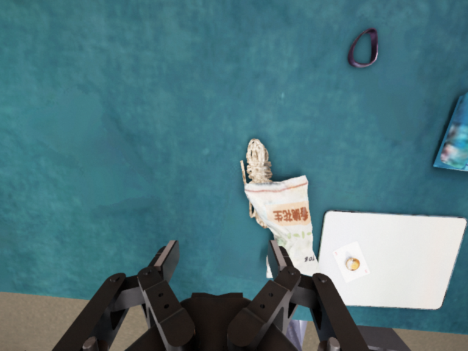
(1) Are you pointing at the white snack bag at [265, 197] closely enough that the miss is under 3.2 cm? True or false?
Solution: false
(2) How far laterally do the gripper fingers have to travel to be aligned with the point at [111, 195]? [centimeters] Digits only. Use signs: + is right.
Solution: -24.1
(3) I need the distance from the fingertips to the playing card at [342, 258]. [centimeters] Digits only.
Solution: 33.9
(4) The gripper should point straight at the dark wristband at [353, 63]. How far must it move in each in-plane direction? [centimeters] Digits only. Use signs: + is right and up.
Solution: (22.1, 23.7)
(5) Is the gripper going to be short of the white snack bag even after moving 7 cm in the direction it points? True or false?
Solution: true
(6) Need to align with the point at [223, 111]: what's my horizontal and vertical correction? [centimeters] Digits only. Count right and up as positive.
Solution: (-1.0, 15.7)
(7) How far are you from the point at [407, 206]? Measure from the fingertips. [centimeters] Digits only.
Solution: 42.0
